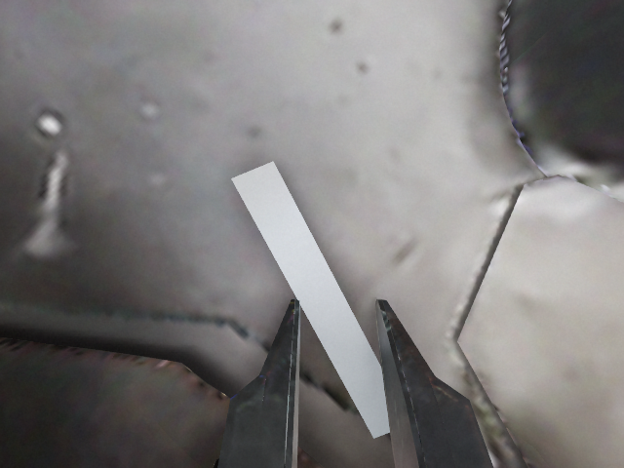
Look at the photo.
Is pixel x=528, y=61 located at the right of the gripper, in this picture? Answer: yes
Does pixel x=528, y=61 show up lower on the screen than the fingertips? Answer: no
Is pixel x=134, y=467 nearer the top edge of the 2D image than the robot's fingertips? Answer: no
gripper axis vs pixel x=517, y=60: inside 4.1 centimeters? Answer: no
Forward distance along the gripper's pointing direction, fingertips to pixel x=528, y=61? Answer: about 2.9 centimeters
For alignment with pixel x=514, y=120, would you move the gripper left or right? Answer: right
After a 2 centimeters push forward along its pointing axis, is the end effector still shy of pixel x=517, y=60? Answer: yes
